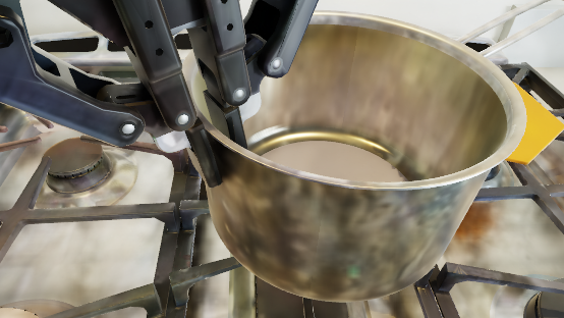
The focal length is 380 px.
Tell me which of the point at (349, 80) and the point at (7, 2) sits nearer to the lens.
Answer:
point at (7, 2)
Tell me which of the point at (442, 113) and the point at (238, 232) sits nearer to the lens.
Answer:
point at (238, 232)
Tell me which of the point at (225, 194) and the point at (273, 173) sits nearer to the lens.
Answer:
point at (273, 173)
Guess how far the point at (226, 2) is from the lens. Give it in centimetres. No need to be exact. Number only.
Answer:
12
In three-dimensional space, how far apart are the point at (238, 232) and the point at (442, 113)? Give it in centimetres. No need to be exact. Number only.
Answer:
16
